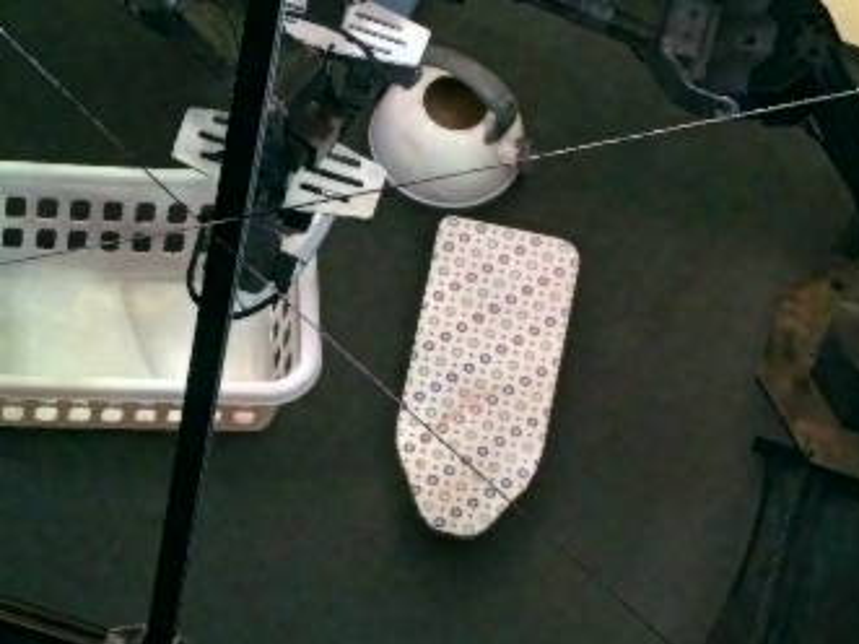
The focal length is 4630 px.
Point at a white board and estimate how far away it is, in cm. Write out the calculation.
Location: (481, 383)
Edge pixels: (408, 367), (552, 398)
Apparent size = √((552 - 408)² + (398 - 367)²) = 147 px
Actual size ≈ 11.5 cm
Depth = focal length · actual size / apparent size = 4630 · 11.5 / 147 = 362.2 cm
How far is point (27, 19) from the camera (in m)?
3.715
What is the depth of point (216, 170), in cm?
330.5
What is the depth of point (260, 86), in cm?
275.8
